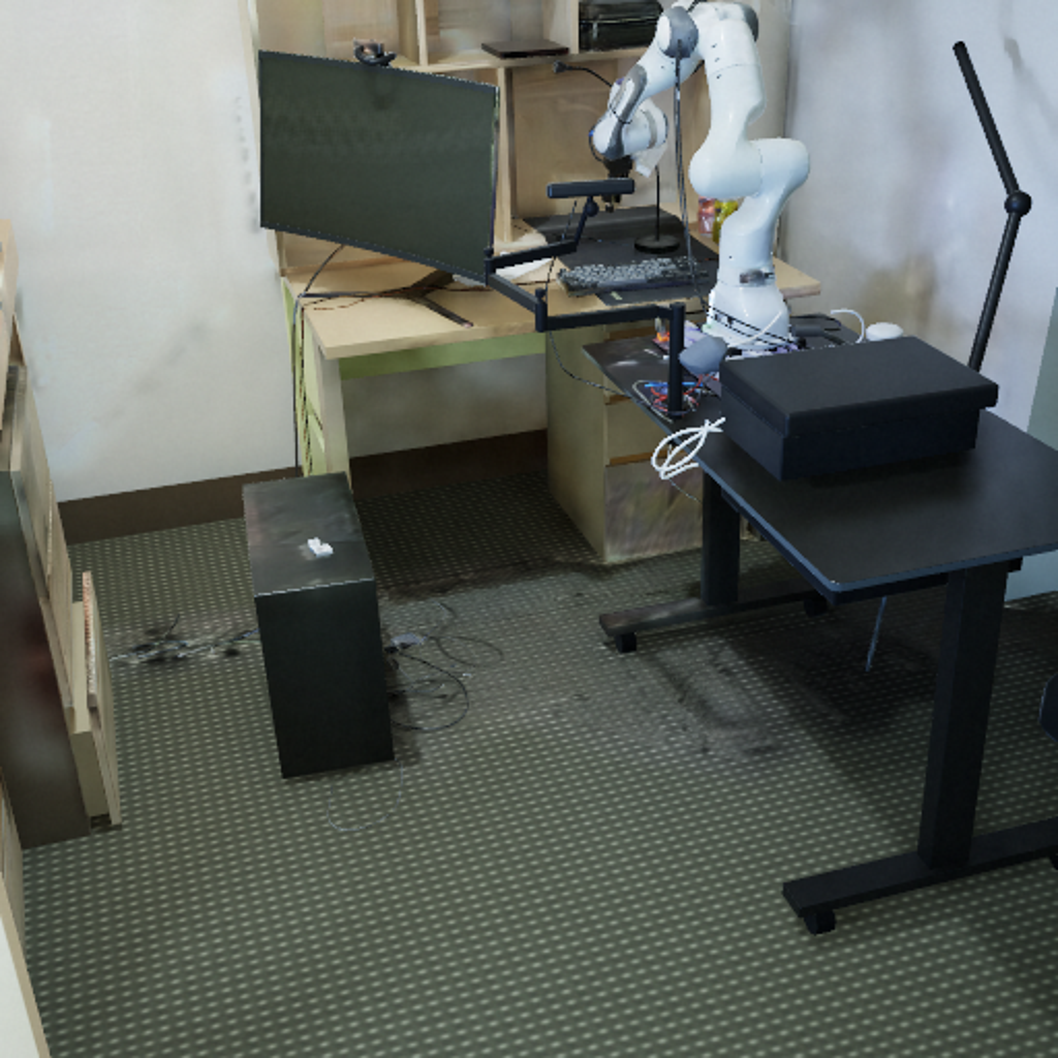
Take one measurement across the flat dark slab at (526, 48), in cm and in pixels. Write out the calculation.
True span ~ 20.5 cm
Edges: (486, 51), (565, 46)
Span in pixels = sqrt((565 - 486)**2 + (51 - 46)**2) = 79 px
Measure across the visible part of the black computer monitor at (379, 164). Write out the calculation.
True span ~ 46.0 cm
Edges: (379, 41), (379, 251)
Span in pixels = 251 - 41 = 210 px
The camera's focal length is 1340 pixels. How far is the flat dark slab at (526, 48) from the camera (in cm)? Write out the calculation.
Distance from the camera = focal length * true span / span in pixels = 1340 * 20.5 / 79 = 347.7 cm
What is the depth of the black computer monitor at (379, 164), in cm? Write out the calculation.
Distance from the camera = focal length * true span / span in pixels = 1340 * 46.0 / 210 = 293.5 cm
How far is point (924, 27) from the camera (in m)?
3.255
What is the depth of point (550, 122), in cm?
372.1
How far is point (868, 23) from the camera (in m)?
3.476
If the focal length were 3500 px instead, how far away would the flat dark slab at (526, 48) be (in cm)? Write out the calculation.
Distance from the camera = focal length * true span / span in pixels = 3500 * 20.5 / 79 = 908.2 cm
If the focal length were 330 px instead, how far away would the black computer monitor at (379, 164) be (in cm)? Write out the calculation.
Distance from the camera = focal length * true span / span in pixels = 330 * 46.0 / 210 = 72.3 cm
